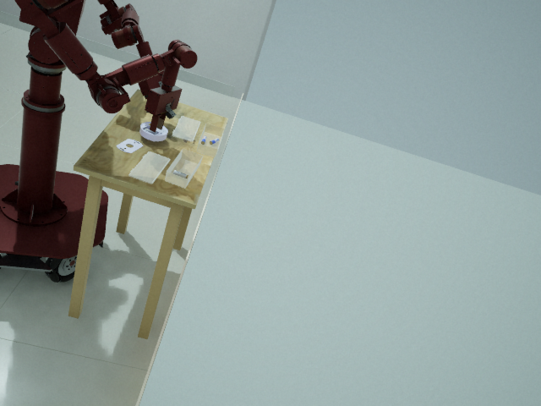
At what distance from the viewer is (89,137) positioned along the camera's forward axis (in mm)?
3133

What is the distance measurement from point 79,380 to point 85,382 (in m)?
0.022

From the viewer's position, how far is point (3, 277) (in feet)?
6.934

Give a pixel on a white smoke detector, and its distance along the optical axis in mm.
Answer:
(146, 124), 1922 mm

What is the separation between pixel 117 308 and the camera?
7.089 feet

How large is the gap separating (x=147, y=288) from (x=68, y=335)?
0.401 m

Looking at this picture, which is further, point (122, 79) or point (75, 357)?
point (75, 357)

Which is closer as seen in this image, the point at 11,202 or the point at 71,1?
the point at 71,1

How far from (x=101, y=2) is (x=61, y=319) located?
1.231 meters

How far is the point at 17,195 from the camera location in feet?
6.932

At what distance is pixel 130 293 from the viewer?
2245 mm

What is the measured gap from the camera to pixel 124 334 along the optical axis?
2.067m

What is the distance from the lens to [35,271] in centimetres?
218.5

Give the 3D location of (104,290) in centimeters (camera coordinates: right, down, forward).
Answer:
(-68.7, 36.2, 221.6)

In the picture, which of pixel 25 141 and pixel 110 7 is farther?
pixel 110 7

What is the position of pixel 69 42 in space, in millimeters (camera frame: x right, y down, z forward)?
(-537, -429, 1434)

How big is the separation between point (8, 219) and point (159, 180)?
29.04 inches

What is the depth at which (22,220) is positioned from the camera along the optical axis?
2.060 m

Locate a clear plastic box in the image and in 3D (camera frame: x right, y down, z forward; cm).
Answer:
[192,161], at (-27.4, -14.7, 188.0)

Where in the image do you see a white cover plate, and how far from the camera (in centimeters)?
[128, 142], 185.6 centimeters
